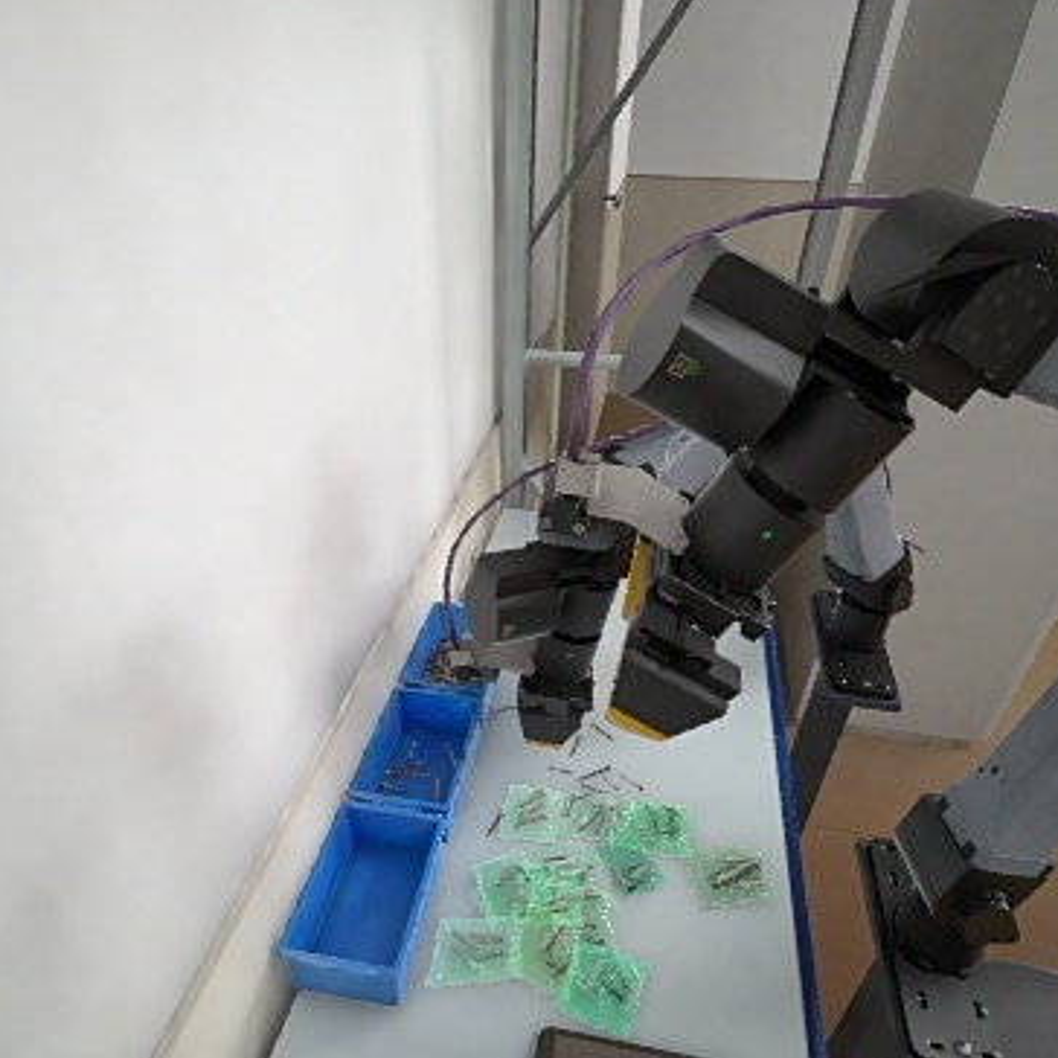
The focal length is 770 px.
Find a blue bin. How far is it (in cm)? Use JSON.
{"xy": [390, 870], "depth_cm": 69.8}
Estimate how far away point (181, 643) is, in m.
0.422
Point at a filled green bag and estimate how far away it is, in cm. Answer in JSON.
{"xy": [748, 885], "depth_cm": 68.4}
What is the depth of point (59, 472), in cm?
31.8
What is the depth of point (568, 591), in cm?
63.0
